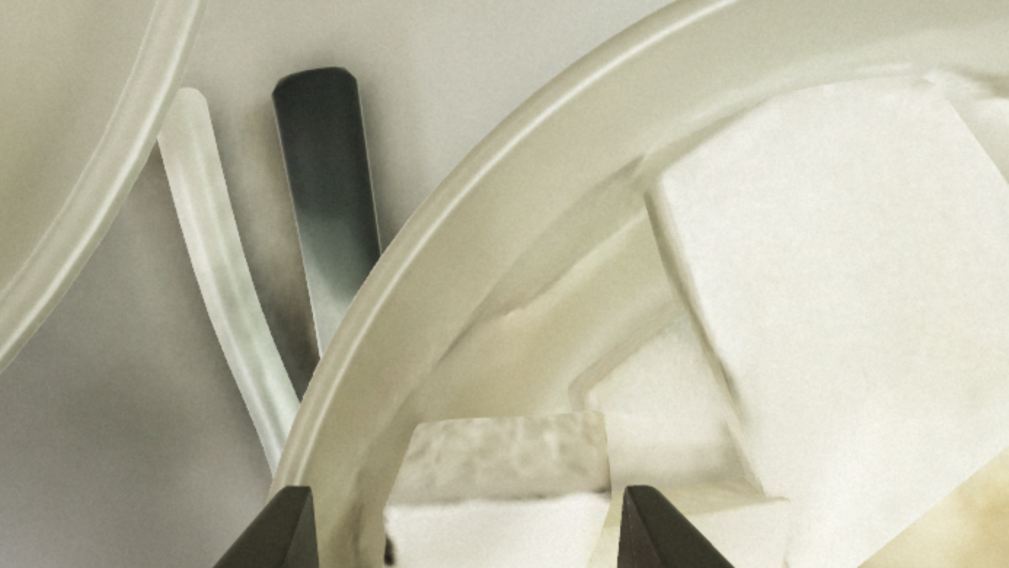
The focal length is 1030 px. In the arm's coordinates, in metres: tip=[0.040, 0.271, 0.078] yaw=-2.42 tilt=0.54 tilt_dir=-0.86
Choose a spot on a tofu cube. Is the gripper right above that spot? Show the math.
Tofu cube: at (511, 529)
Going straight down, the gripper lands at: (464, 503)
Error right in the image ~ 0.006 m
Error up in the image ~ -0.004 m
Image right, in the arm's axes = (cos(yaw), sin(yaw)) = (cos(-2.42), sin(-2.42)) = (-0.751, -0.661)
Image up, in the arm's axes = (-sin(yaw), cos(yaw)) = (0.661, -0.751)
Move = error right * image right + error up * image up = 0.006 * (-0.751, -0.661) + (-0.004) * (0.661, -0.751) = (-0.007, -0.001) m
Target = tip + move = (0.040, 0.271) + (-0.007, -0.001) = (0.033, 0.270) m
Distance to move = sqrt((-0.007)**2 + (-0.001)**2) = 0.007 m
Lined up (within 0.02 m)? 0.007 < 0.02, so yes
